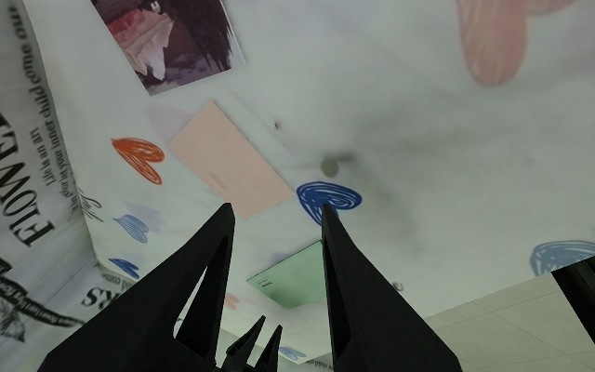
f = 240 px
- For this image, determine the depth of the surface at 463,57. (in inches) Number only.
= 6.9
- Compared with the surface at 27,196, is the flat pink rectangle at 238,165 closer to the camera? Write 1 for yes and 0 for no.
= 1
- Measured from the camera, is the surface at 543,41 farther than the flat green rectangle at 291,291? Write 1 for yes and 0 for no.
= 0
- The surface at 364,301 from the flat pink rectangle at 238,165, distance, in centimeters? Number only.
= 25.3
